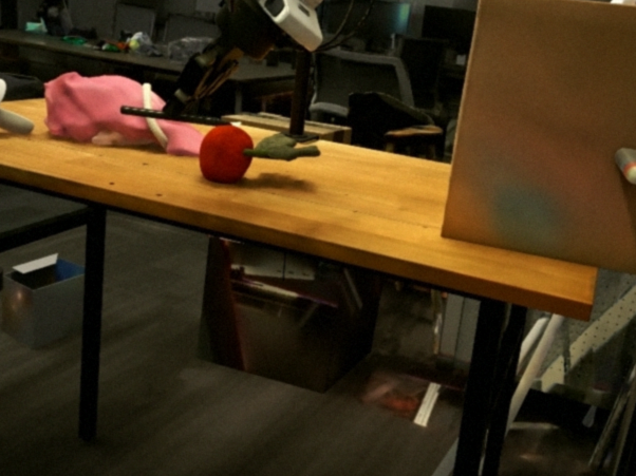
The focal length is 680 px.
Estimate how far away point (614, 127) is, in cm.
80.3
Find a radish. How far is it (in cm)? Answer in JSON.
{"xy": [228, 154], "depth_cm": 98.8}
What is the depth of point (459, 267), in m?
0.792
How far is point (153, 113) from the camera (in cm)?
85.8
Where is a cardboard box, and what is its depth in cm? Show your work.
Position in the image: (535, 102)
Endpoints: (555, 259), (600, 1)
Span in the image = sqrt((600 - 555)^2 + (259 - 1)^2) = 262 px
True span: about 31.0 cm
Depth = focal length * true span / span in the image = 680 * 31.0 / 262 = 80.5 cm
